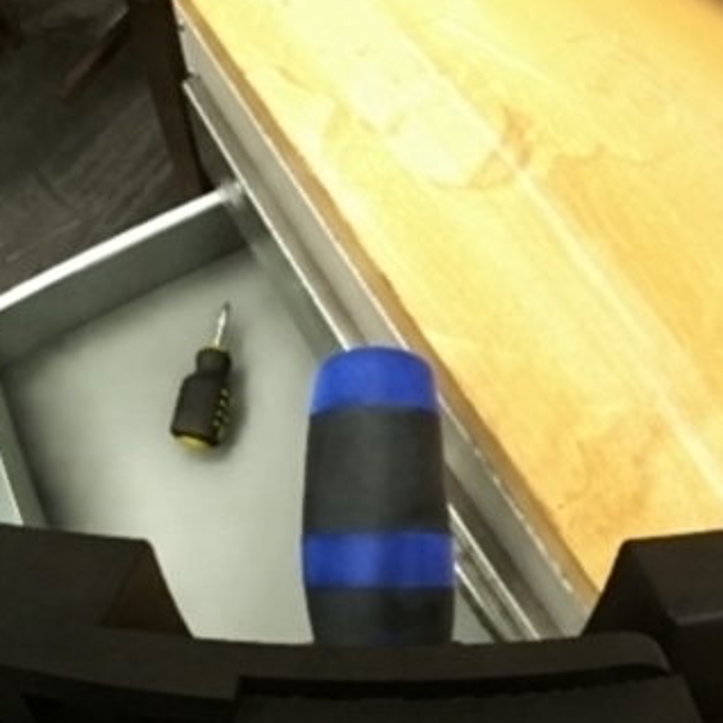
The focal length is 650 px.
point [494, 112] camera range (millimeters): 247
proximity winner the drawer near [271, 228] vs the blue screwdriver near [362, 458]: blue screwdriver
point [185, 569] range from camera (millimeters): 370
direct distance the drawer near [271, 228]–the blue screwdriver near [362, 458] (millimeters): 176
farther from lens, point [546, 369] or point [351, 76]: point [351, 76]
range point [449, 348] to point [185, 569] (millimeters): 250
